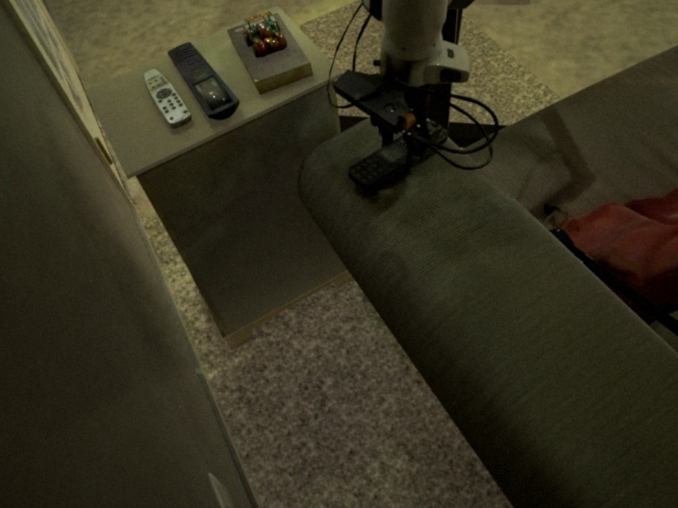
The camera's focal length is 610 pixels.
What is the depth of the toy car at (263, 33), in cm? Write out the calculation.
True span: about 7.8 cm
Opposite edges: (256, 14), (270, 53)
Span in pixels = sqrt((270 - 256)^2 + (53 - 14)^2) = 41 px
Depth = focal length * true span / span in pixels = 610 * 7.8 / 41 = 116.0 cm
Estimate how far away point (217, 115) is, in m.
1.053
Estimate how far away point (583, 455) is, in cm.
72.8
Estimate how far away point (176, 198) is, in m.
1.127
